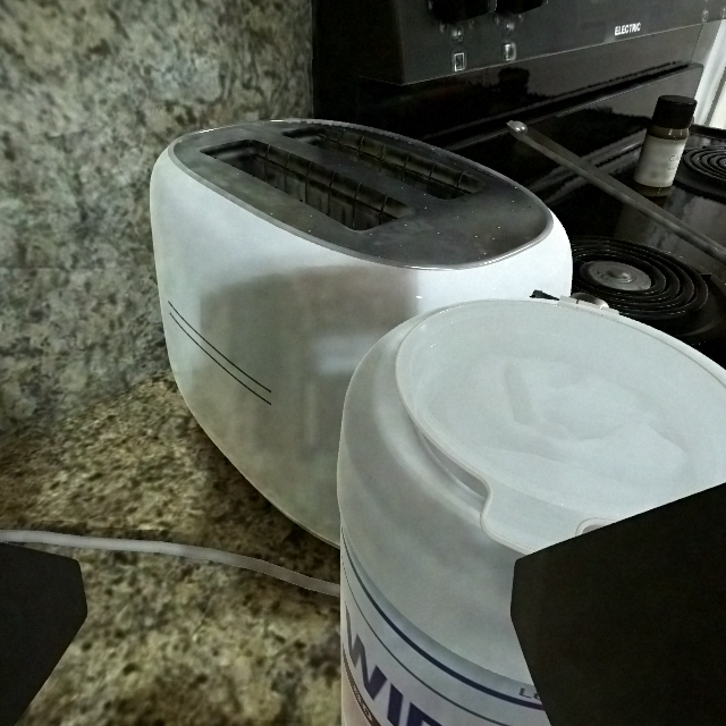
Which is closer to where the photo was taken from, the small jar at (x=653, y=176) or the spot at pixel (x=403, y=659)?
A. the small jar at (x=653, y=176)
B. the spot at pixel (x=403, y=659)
B. the spot at pixel (x=403, y=659)
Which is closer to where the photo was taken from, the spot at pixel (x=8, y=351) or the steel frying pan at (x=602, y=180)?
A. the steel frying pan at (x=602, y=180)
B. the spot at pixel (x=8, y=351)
B. the spot at pixel (x=8, y=351)
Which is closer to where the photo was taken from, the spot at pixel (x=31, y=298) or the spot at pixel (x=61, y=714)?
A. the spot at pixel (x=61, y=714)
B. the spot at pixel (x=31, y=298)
A. the spot at pixel (x=61, y=714)
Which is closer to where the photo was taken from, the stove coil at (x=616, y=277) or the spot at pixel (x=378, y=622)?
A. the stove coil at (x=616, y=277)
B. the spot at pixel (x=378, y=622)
B. the spot at pixel (x=378, y=622)
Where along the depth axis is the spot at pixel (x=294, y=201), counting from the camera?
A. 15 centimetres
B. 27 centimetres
B. 27 centimetres
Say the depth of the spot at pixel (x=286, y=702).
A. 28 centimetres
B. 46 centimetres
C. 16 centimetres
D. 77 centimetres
A. 28 centimetres
